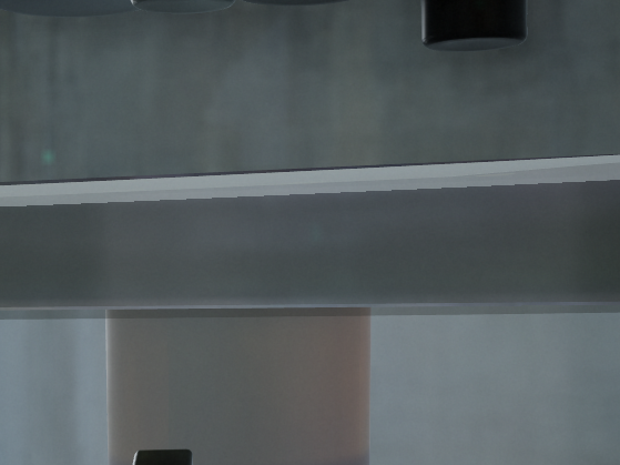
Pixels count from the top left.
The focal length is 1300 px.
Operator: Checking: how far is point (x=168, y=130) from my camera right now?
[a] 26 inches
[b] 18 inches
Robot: [b]
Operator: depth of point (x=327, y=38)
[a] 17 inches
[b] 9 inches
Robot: [a]
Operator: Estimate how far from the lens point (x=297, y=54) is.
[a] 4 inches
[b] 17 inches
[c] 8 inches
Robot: [b]
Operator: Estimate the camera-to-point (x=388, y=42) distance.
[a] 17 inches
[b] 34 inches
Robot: [a]
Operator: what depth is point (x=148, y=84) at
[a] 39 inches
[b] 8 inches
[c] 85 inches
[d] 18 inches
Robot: [d]
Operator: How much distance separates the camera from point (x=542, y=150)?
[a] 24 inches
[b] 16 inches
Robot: [b]
